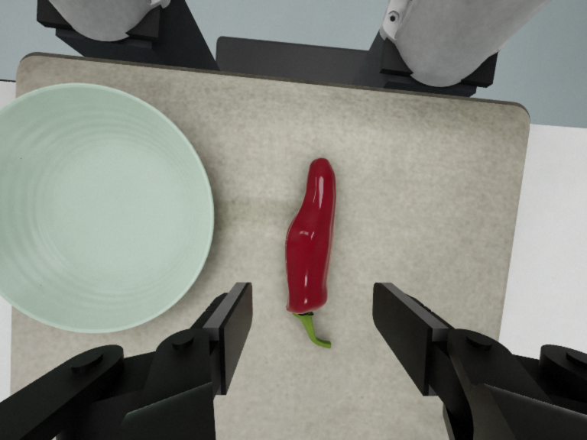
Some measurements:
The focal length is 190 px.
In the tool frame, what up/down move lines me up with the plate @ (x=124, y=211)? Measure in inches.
1.6 inches up.
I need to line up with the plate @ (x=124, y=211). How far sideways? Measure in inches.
6.5 inches to the left.
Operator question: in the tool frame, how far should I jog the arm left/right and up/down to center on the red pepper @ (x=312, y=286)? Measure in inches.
0.2 inches to the right, 0.7 inches down.
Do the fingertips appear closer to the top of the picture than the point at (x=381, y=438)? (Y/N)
Y.
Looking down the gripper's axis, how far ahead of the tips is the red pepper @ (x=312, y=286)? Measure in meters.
0.059 meters.
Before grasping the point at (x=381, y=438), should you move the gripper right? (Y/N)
Y.
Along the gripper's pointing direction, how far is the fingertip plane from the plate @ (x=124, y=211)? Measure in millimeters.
86 millimeters.
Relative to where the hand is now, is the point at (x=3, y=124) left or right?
Left.
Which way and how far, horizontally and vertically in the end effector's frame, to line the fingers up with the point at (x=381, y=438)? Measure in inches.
3.2 inches to the right, 7.8 inches down.
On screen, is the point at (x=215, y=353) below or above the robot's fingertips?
Below.
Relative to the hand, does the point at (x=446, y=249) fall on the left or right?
Right.
